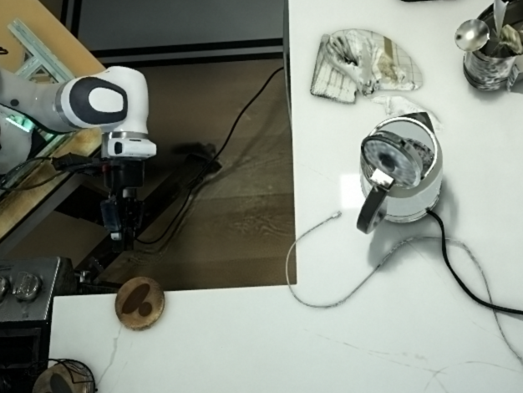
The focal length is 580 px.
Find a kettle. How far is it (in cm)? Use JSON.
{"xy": [412, 170], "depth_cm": 87.1}
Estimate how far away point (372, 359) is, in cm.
107.8
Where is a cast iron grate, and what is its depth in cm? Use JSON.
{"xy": [36, 333], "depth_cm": 113.7}
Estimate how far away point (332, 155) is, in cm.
119.3
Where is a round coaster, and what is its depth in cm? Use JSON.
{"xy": [134, 297], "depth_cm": 114.9}
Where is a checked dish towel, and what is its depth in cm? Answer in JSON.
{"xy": [352, 52], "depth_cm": 120.5}
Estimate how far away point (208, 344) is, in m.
1.118
